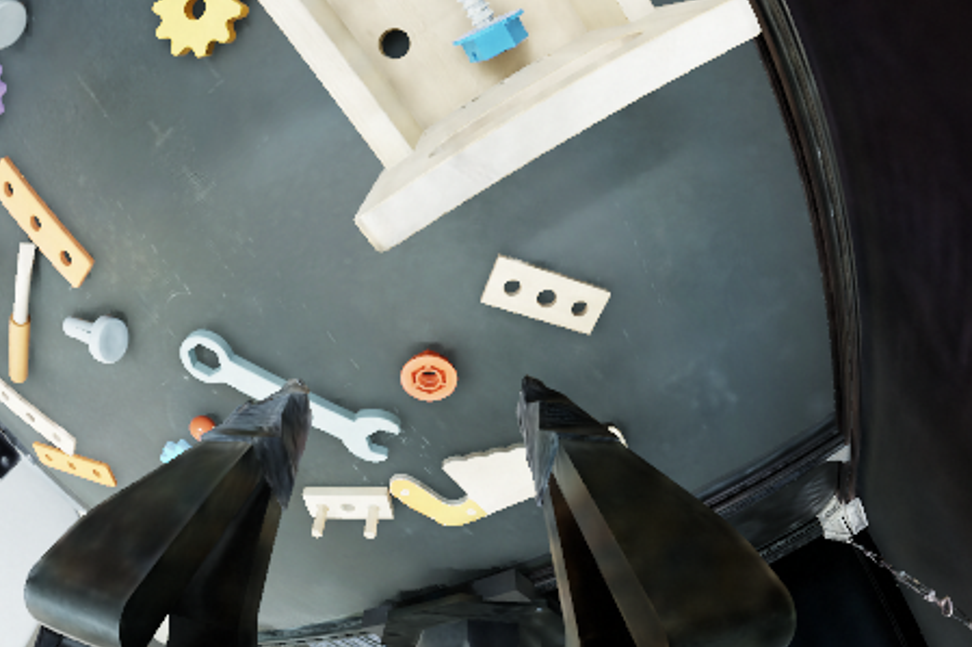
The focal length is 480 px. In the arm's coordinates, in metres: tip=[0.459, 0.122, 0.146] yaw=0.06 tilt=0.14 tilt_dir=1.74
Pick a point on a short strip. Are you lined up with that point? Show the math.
Short strip: pixel (594, 308)
Where the gripper would land: (435, 205)
Error right in the image ≈ 0.093 m
Error up in the image ≈ -0.059 m
Image right, in the arm's axes = (cos(yaw), sin(yaw)) = (cos(0.06), sin(0.06)) = (0.998, 0.060)
Image up, in the arm's axes = (-sin(yaw), cos(yaw)) = (-0.060, 0.998)
Move = error right * image right + error up * image up = 0.093 * (0.998, 0.060) + (-0.059) * (-0.060, 0.998) = (0.096, -0.053) m
Target = tip + move = (0.459, 0.122) + (0.096, -0.053) = (0.555, 0.069) m
Length of the move = sqrt(0.096^2 + (-0.053)^2) = 0.110 m
Lined up (within 0.02 m)? 0.110 >= 0.02, so no
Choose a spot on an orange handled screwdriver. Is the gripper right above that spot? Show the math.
Orange handled screwdriver: pixel (27, 252)
Where the gripper would land: (435, 205)
Error right in the image ≈ -0.293 m
Error up in the image ≈ -0.012 m
Image right, in the arm's axes = (cos(yaw), sin(yaw)) = (cos(0.06), sin(0.06)) = (0.998, 0.060)
Image up, in the arm's axes = (-sin(yaw), cos(yaw)) = (-0.060, 0.998)
Move = error right * image right + error up * image up = -0.293 * (0.998, 0.060) + (-0.012) * (-0.060, 0.998) = (-0.292, -0.030) m
Target = tip + move = (0.459, 0.122) + (-0.292, -0.030) = (0.167, 0.092) m
Length of the move = sqrt((-0.292)^2 + (-0.030)^2) = 0.294 m
Lined up (within 0.02 m)? 0.294 >= 0.02, so no
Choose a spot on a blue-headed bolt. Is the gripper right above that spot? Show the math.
Blue-headed bolt: pixel (477, 44)
Where the gripper would land: (435, 205)
Error right in the image ≈ 0.018 m
Error up in the image ≈ 0.083 m
Image right, in the arm's axes = (cos(yaw), sin(yaw)) = (cos(0.06), sin(0.06)) = (0.998, 0.060)
Image up, in the arm's axes = (-sin(yaw), cos(yaw)) = (-0.060, 0.998)
Move = error right * image right + error up * image up = 0.018 * (0.998, 0.060) + 0.083 * (-0.060, 0.998) = (0.013, 0.084) m
Target = tip + move = (0.459, 0.122) + (0.013, 0.084) = (0.472, 0.206) m
Length of the move = sqrt(0.013^2 + 0.084^2) = 0.085 m
Lined up (within 0.02 m)? 0.085 >= 0.02, so no
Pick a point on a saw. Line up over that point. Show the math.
Saw: pixel (486, 474)
Where the gripper would land: (435, 205)
Error right in the image ≈ 0.035 m
Error up in the image ≈ -0.200 m
Image right, in the arm's axes = (cos(yaw), sin(yaw)) = (cos(0.06), sin(0.06)) = (0.998, 0.060)
Image up, in the arm's axes = (-sin(yaw), cos(yaw)) = (-0.060, 0.998)
Move = error right * image right + error up * image up = 0.035 * (0.998, 0.060) + (-0.200) * (-0.060, 0.998) = (0.047, -0.198) m
Target = tip + move = (0.459, 0.122) + (0.047, -0.198) = (0.506, -0.076) m
Length of the move = sqrt(0.047^2 + (-0.198)^2) = 0.204 m
Already lined up (within 0.02 m)? 0.204 >= 0.02, so no
